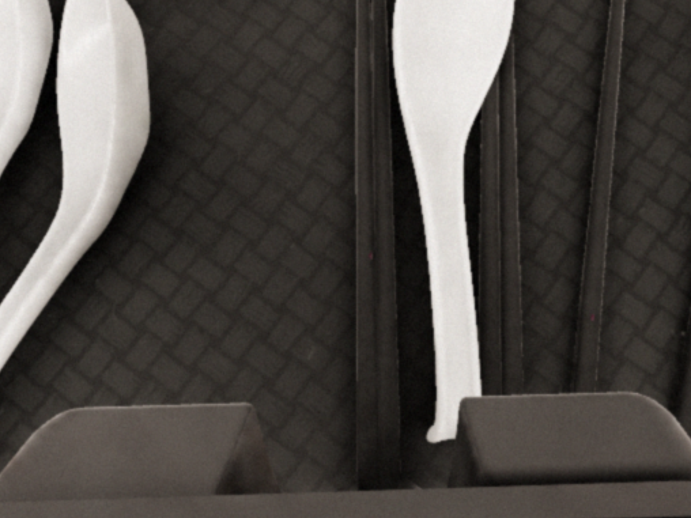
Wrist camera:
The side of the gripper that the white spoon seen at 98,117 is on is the left.
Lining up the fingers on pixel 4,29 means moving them 12 centimeters left and 12 centimeters up.
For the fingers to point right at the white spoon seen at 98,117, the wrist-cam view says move up.
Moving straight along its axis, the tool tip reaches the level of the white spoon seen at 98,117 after 7 centimeters.
